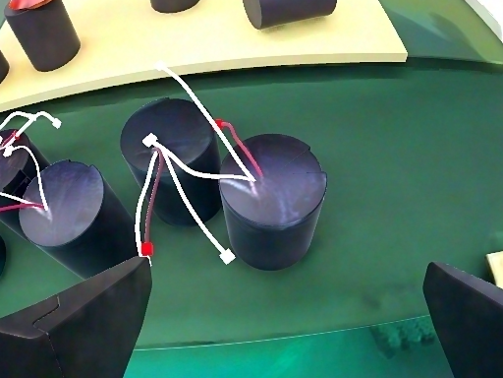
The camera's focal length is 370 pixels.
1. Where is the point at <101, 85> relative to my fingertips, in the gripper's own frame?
Left by 20.1cm / up by 5.7cm / forward by 33.9cm
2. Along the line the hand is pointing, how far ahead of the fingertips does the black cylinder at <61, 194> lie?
Approx. 14.5cm
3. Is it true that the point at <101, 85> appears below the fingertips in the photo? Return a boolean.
False
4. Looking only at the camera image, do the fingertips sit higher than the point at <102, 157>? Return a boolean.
False
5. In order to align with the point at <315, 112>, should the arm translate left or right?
Right
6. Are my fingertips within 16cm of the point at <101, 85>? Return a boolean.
False
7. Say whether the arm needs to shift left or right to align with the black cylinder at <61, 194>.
Left
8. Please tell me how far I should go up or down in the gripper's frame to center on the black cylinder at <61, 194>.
Down by 2.1cm
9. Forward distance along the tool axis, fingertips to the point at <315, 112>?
Approx. 33.0cm
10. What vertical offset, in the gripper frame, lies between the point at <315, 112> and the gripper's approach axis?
Up by 1.9cm
